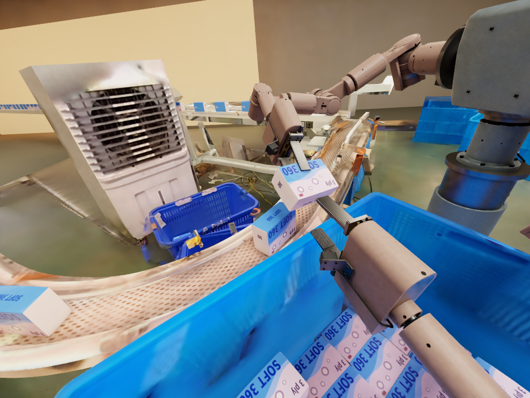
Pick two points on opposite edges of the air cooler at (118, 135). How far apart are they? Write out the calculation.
Physical span ~ 82.7 cm
Opposite edges: (73, 163), (175, 102)
Span in pixels = sqrt((175 - 73)**2 + (163 - 102)**2) = 119 px
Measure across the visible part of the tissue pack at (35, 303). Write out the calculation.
Physical span ~ 10.1 cm
Opposite edges: (34, 335), (36, 286)
Span in pixels = sqrt((36 - 34)**2 + (335 - 286)**2) = 49 px
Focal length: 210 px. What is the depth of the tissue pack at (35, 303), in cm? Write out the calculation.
Depth = focal length * physical span / span in pixels = 210 * 10.1 / 49 = 43.3 cm
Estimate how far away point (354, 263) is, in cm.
30.9
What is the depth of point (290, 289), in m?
0.511
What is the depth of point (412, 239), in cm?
59.4
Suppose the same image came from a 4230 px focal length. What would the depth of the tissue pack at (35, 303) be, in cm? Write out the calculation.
Depth = focal length * physical span / span in pixels = 4230 * 10.1 / 49 = 871.9 cm
